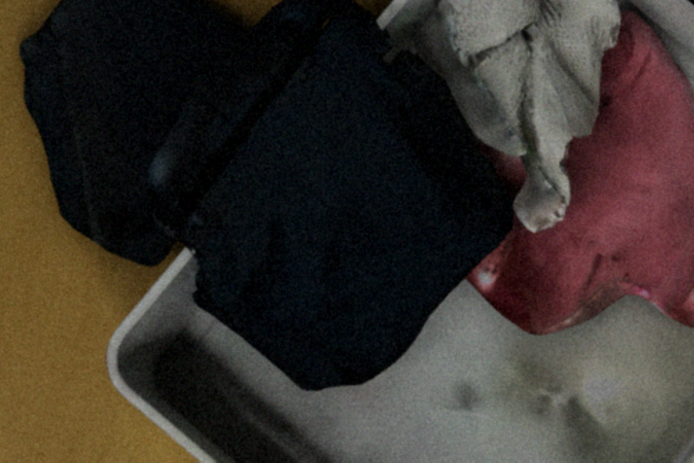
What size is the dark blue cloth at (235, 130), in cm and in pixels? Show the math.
True size ≈ 29.3 cm
Edges: (61, 0), (450, 292)
Size in pixels = sqrt((450 - 61)^2 + (292 - 0)^2) = 486 px
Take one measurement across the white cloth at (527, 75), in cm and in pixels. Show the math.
True size ≈ 11.2 cm
Edges: (414, 39), (599, 99)
Size in pixels = sqrt((599 - 414)^2 + (99 - 39)^2) = 194 px
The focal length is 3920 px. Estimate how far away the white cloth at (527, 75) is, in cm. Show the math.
Distance from the camera = focal length * true size / size in pixels = 3920 * 11.2 / 194 = 226.3 cm
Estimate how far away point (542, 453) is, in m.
2.280
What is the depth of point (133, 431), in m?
2.289
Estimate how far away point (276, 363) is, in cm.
225.0
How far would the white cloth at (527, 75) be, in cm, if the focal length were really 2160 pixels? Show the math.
Distance from the camera = focal length * true size / size in pixels = 2160 * 11.2 / 194 = 124.7 cm
